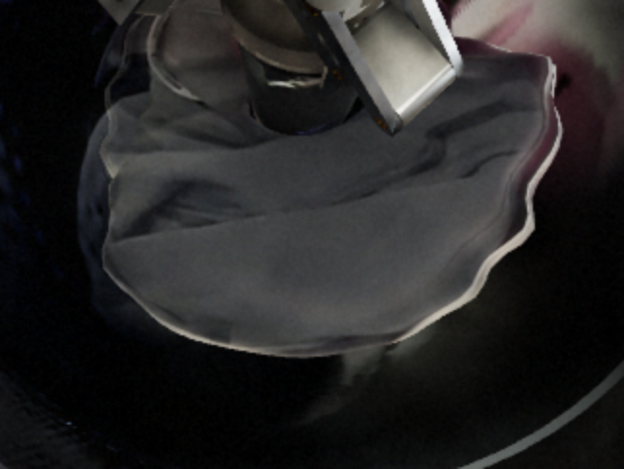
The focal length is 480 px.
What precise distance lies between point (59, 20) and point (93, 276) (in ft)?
0.754

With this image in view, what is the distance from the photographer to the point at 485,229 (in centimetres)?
32.7

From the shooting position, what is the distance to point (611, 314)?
22.2cm

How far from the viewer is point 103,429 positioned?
7.55 inches

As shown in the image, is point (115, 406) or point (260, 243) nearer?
point (115, 406)

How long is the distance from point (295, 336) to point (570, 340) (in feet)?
0.589

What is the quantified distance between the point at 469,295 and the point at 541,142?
126 millimetres

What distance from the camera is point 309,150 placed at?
32.8 centimetres

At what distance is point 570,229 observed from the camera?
0.317 meters

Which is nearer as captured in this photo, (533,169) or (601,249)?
(601,249)

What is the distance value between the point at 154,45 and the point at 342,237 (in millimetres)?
311

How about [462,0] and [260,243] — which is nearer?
[260,243]

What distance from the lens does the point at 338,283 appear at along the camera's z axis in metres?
0.318

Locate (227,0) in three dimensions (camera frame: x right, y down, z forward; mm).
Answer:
(-33, -94, 173)

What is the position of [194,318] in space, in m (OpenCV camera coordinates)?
(-0.077, 0.057, 0.308)

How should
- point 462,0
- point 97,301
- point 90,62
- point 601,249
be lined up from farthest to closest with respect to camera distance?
point 462,0 > point 90,62 > point 97,301 > point 601,249

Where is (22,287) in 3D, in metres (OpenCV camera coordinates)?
(-0.169, 0.035, 0.243)

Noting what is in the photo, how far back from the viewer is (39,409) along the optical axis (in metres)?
0.152

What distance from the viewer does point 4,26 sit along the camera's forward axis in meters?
0.276

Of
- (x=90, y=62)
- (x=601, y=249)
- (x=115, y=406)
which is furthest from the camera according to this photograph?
(x=90, y=62)

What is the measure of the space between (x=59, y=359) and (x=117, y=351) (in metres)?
0.057

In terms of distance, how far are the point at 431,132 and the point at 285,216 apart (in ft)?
0.401

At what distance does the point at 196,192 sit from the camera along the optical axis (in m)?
0.304
